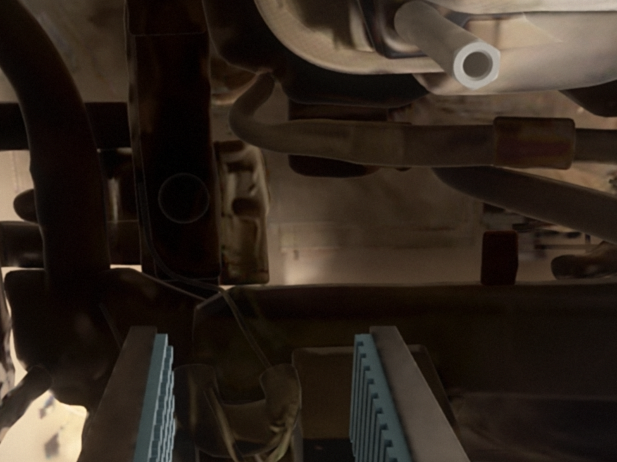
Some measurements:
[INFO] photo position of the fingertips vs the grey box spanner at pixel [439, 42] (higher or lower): lower
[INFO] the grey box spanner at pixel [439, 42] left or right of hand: right
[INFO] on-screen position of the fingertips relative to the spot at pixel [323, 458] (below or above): above
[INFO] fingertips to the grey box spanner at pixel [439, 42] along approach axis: 9.2 cm
